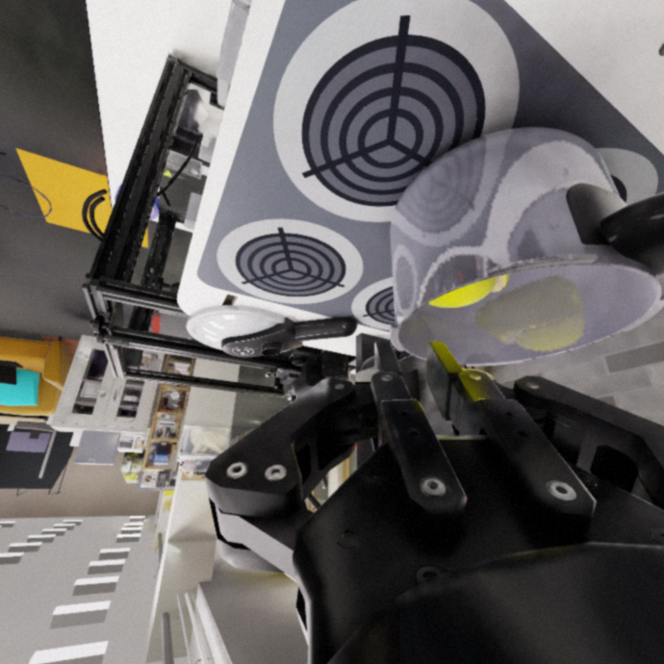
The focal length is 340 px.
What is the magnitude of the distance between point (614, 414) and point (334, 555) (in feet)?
0.30

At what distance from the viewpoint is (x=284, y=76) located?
0.15m

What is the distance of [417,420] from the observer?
9.2cm

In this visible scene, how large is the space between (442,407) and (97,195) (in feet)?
1.26

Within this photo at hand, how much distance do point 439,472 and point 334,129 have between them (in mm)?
164

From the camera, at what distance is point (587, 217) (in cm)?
13.4

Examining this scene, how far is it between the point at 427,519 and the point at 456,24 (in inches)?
6.66

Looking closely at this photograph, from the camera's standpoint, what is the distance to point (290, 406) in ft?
0.35

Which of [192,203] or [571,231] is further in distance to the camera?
[192,203]

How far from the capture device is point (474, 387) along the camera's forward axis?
0.381ft

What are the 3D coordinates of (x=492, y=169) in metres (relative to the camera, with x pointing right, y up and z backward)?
(0.072, 0.073, -0.152)

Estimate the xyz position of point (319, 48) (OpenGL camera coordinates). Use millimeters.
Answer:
(-5, 115, -138)

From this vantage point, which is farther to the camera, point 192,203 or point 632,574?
point 192,203

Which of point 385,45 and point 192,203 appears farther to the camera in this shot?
point 192,203

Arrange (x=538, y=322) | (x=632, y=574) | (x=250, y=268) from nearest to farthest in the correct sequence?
(x=632, y=574)
(x=538, y=322)
(x=250, y=268)

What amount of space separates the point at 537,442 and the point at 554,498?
0.70 inches

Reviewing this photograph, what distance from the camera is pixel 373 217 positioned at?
224 millimetres

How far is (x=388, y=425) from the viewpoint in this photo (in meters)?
0.09

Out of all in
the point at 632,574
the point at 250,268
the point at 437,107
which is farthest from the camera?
the point at 250,268

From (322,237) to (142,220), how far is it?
0.34 metres

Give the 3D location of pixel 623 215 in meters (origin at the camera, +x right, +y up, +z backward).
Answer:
(0.105, 0.042, -0.122)

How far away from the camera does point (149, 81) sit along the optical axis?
2.097ft

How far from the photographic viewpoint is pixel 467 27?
131mm
